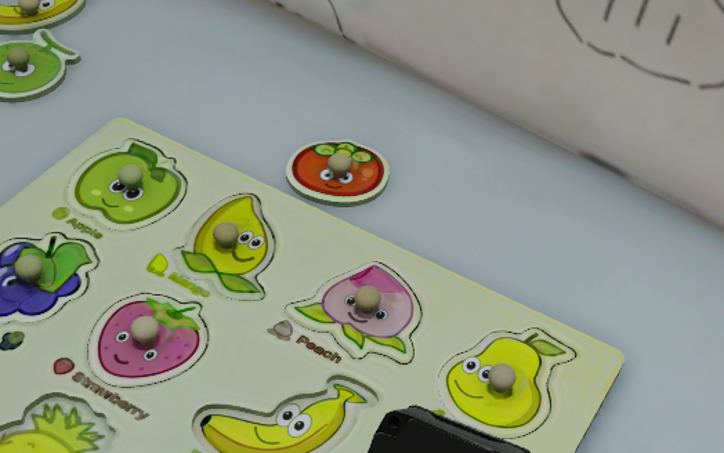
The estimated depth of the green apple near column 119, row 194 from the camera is 50.3 centimetres.
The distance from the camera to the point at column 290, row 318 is 45.0 centimetres.
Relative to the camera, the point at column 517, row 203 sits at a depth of 51.2 centimetres.
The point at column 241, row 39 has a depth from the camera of 60.5 centimetres.
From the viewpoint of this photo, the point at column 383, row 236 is 49.4 centimetres away.
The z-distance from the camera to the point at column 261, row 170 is 52.6 centimetres.
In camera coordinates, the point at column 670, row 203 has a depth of 51.3 centimetres.
